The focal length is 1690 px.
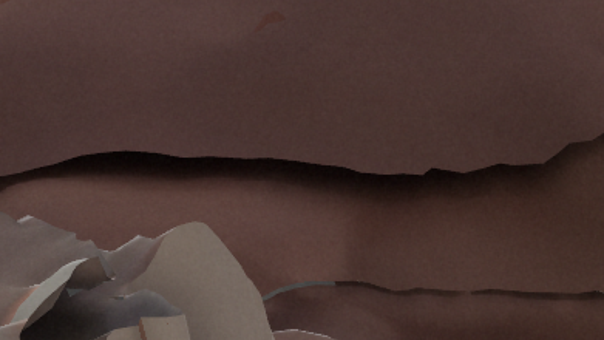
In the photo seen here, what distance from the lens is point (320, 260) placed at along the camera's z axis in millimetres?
395

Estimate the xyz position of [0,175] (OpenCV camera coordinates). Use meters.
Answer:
(-0.073, 0.001, 0.407)

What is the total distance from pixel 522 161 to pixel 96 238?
104 millimetres

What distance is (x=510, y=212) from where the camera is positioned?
0.41 meters

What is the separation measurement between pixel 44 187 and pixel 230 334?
0.19 m

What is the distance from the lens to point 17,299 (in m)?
0.20

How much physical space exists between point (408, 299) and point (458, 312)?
0.039ft

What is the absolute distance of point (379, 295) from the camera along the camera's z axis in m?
0.40

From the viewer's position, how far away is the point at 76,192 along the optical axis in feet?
1.30

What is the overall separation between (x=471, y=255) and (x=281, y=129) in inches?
2.19

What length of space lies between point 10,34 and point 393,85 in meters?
0.10

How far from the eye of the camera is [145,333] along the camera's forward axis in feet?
0.64

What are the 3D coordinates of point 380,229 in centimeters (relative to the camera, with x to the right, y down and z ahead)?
(1.9, 1.4, 40.4)

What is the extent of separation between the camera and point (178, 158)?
1.365 feet

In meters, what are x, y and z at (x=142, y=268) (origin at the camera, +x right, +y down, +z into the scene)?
(-0.020, 0.013, 0.216)

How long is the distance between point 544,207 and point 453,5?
60mm

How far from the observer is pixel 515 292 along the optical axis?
15.67 inches

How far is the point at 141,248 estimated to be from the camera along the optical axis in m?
0.22
